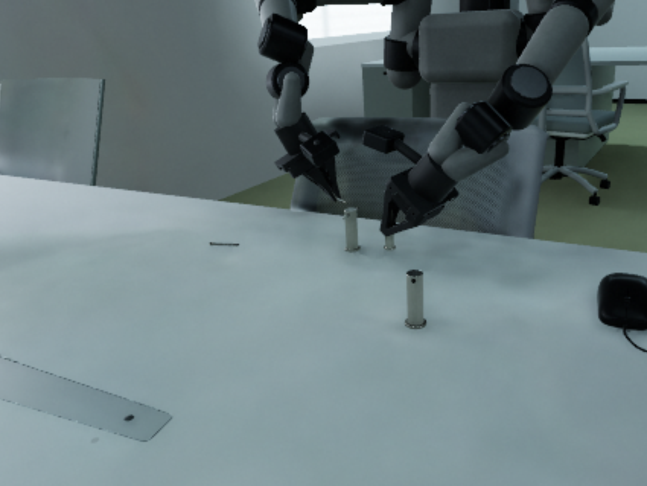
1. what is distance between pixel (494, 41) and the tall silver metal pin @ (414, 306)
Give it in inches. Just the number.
26.1
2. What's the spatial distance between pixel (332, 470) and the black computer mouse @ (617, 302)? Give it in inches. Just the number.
14.7
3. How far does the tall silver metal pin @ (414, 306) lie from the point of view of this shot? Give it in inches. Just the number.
25.8
